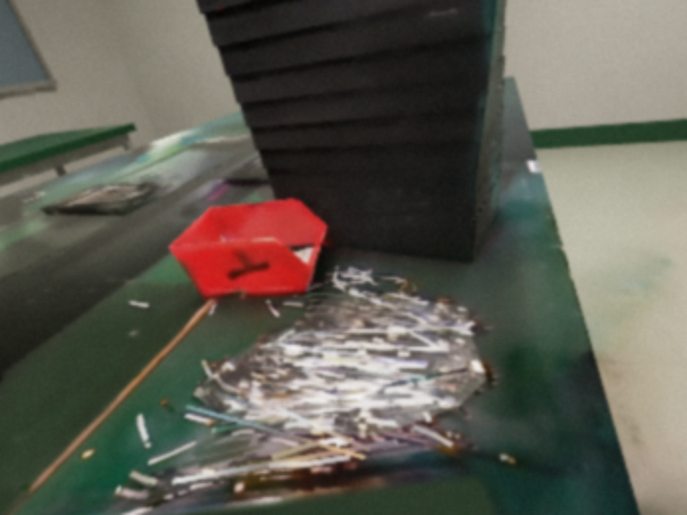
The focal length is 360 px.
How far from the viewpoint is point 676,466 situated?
0.824m

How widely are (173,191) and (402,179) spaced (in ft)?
2.034

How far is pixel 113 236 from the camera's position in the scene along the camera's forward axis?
0.615m

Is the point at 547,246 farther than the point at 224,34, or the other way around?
the point at 547,246

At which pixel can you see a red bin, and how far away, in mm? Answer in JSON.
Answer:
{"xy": [216, 258], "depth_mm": 357}

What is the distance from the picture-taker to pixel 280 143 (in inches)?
16.21

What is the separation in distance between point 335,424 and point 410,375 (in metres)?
0.066

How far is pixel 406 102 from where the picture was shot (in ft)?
1.092

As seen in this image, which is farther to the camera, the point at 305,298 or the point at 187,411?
the point at 305,298

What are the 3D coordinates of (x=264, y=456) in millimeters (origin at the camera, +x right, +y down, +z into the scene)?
(-51, 128, 215)

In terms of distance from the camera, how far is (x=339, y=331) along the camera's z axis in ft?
1.018

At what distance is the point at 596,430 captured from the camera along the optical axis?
0.664 ft

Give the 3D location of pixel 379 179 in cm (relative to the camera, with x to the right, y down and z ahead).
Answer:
(3.7, -7.8, 38.8)

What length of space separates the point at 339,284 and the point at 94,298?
308mm

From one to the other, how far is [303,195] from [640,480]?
104.0 centimetres

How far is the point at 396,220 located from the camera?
0.400 meters

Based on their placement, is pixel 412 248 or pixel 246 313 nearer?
pixel 246 313

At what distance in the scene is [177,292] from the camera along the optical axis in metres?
0.417
